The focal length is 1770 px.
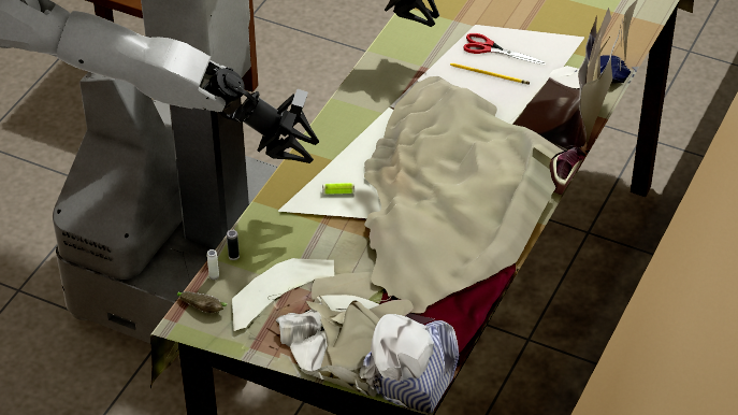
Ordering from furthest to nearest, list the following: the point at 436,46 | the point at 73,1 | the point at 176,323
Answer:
the point at 73,1
the point at 436,46
the point at 176,323

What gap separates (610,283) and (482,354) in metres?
0.400

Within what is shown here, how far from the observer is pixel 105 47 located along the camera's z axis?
3.328 metres

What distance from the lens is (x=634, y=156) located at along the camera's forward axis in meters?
4.728

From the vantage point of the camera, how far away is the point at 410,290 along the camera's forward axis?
3.363m

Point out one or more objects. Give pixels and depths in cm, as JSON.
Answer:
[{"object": "crumpled cloth", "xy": [407, 344], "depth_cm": 312.4}, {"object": "maroon cloth", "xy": [473, 300], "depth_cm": 334.8}, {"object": "white cloth", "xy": [313, 348], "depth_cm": 326.8}, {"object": "large white paper sheet", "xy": [545, 46], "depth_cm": 389.8}, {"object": "brown sheet", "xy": [563, 111], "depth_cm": 373.2}, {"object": "large beige fabric", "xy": [482, 220], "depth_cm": 347.6}]

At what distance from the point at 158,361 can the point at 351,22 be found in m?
1.940

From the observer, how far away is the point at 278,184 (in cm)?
359.8

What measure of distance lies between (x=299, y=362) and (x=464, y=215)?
46.8 centimetres

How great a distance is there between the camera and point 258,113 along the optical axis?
11.124ft

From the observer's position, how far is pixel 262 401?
163.19 inches

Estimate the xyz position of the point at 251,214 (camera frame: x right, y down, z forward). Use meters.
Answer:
(-0.234, 0.014, 3.538)

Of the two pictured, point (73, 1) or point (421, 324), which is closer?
point (421, 324)

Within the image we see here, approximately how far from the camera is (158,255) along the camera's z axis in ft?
13.576

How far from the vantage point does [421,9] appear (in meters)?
3.733

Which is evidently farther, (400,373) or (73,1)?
(73,1)

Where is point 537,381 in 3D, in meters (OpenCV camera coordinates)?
(0.399, 0.410, 4.183)

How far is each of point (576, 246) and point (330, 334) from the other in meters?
1.364
